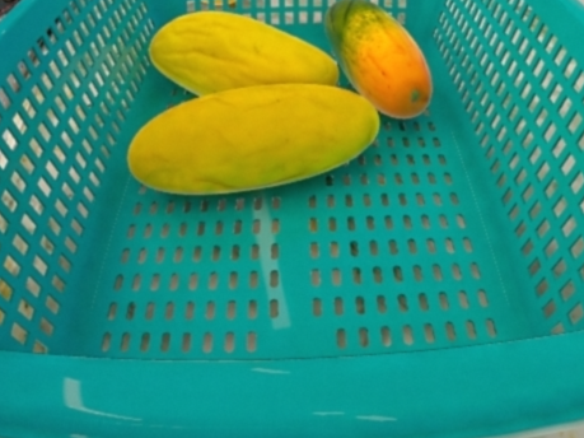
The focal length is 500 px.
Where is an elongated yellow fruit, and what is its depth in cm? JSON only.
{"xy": [195, 161], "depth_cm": 20.9}
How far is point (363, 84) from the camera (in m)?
0.271
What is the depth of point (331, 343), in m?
0.193
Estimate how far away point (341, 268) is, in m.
0.218
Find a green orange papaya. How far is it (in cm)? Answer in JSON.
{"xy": [363, 31], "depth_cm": 27.0}
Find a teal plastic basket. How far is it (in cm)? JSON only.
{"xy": [373, 392], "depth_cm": 7.4}
